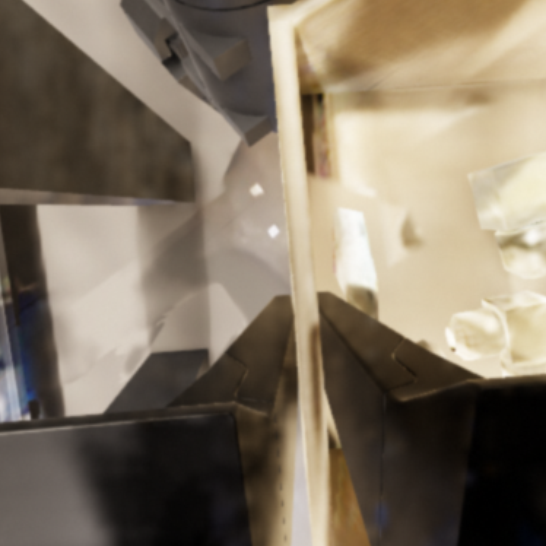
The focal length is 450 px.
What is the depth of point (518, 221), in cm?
13.5
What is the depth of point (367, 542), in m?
0.115
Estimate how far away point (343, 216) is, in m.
0.149
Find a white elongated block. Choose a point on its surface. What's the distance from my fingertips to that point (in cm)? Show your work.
Where the fingertips would meet: pixel (299, 314), depth ~ 11.3 cm
White elongated block: pixel (346, 241), depth ~ 14.9 cm
Forward = object depth - fingertip depth = 14.9 - 11.3 = 3.6 cm
Right of the fingertips ~ 1.6 cm
Down from the fingertips ~ -2.0 cm
Total distance = sqrt(forward**2 + right**2 + down**2) = sqrt(3.6**2 + 1.6**2 + (-2.0)**2) = 4.4 cm
